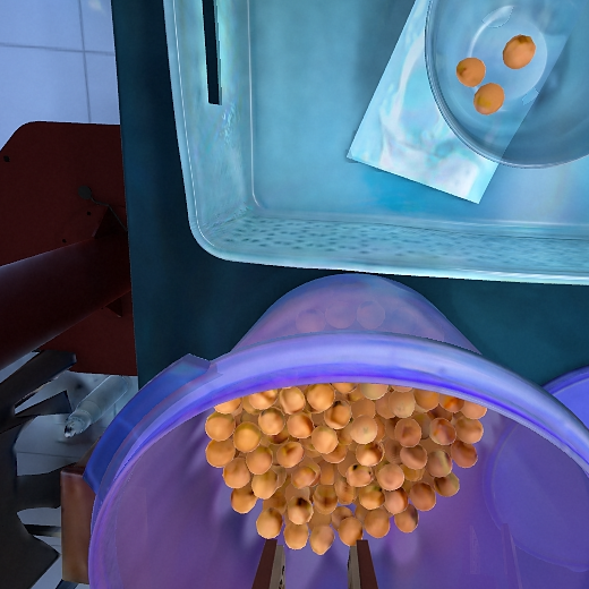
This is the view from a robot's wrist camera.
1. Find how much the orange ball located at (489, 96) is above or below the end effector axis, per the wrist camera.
That's 7.3 inches up, gripper frame.
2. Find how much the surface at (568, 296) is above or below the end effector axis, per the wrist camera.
That's 2.5 inches up, gripper frame.
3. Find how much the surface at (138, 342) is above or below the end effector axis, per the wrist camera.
That's 0.9 inches up, gripper frame.
